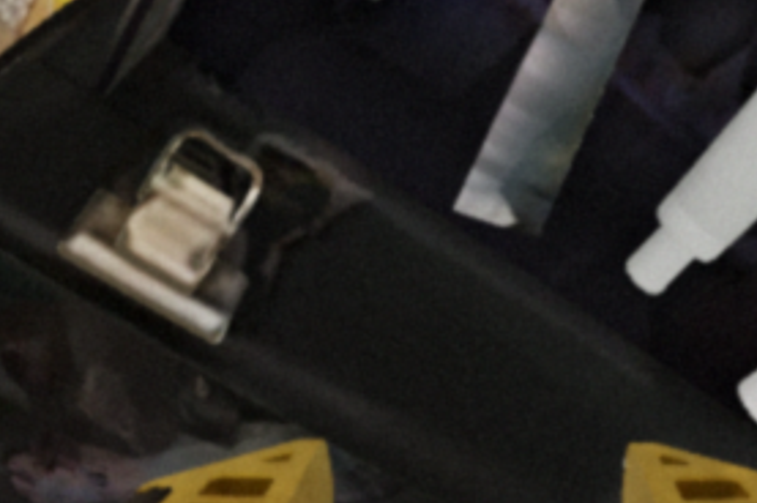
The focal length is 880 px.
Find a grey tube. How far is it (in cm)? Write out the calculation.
Position in the image: (504, 165)
Opposite edges: (538, 33), (614, 66)
Apparent size = √((614 − 538)² + (66 − 33)²) = 83 px
True size ≈ 2.7 cm
Distance from the camera = focal length × true size ÷ apparent size = 880 × 2.7 ÷ 83 = 28.6 cm
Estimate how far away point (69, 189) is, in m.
0.22
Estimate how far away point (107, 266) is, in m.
0.20
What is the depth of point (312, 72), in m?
0.30
